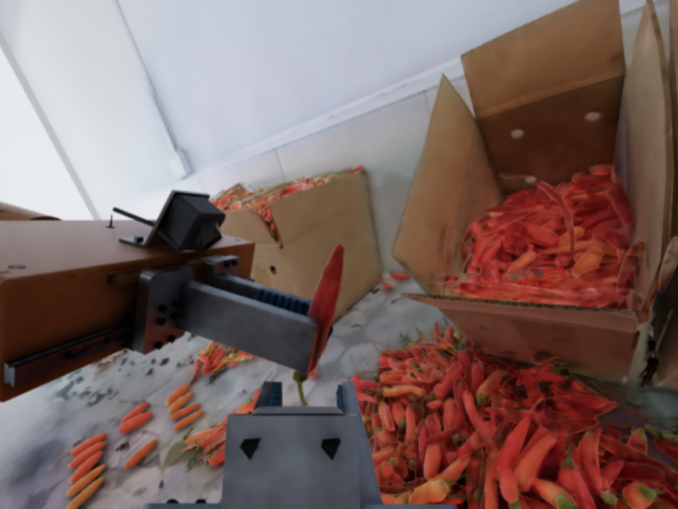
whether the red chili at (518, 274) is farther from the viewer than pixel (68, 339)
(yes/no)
Yes.
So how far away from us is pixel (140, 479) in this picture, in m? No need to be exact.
0.38 m.
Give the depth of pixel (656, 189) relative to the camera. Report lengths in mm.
208 mm.
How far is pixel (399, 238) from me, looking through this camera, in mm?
289 mm.
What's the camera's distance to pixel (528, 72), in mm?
359 mm.
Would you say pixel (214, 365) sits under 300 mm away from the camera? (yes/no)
No.
